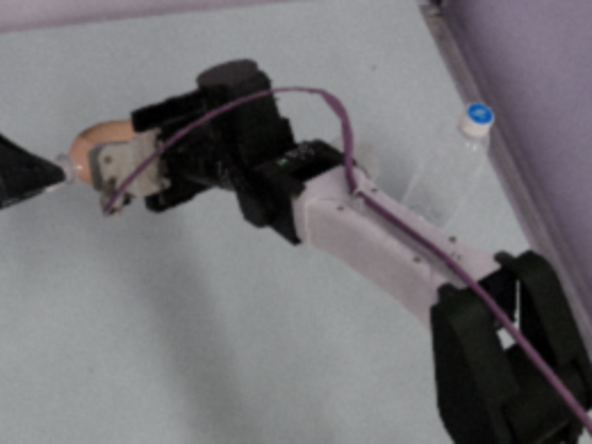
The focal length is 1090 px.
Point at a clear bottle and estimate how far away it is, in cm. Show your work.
Position in the image: (438, 183)
Endpoints: (417, 161), (475, 185)
Apparent size = √((475 − 417)² + (185 − 161)²) = 63 px
Physical size ≈ 6.5 cm
Distance = focal length × physical size / apparent size = 1090 × 6.5 / 63 = 112.5 cm
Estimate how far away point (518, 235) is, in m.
1.27
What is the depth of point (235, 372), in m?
1.14
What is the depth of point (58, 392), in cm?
111.4
